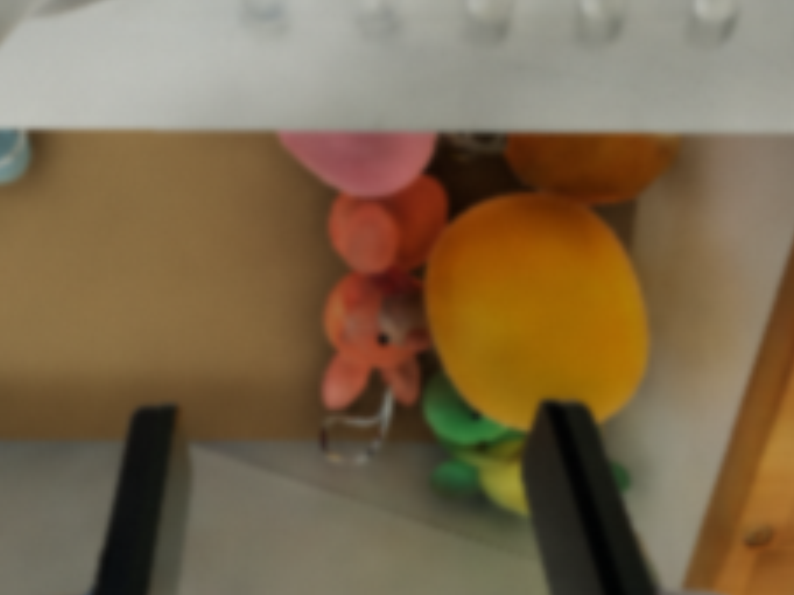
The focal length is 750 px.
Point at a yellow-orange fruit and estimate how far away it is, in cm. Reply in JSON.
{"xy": [508, 323], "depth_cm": 18.8}
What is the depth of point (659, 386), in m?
0.219
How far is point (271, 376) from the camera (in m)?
0.262
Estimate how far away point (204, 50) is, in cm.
12.5
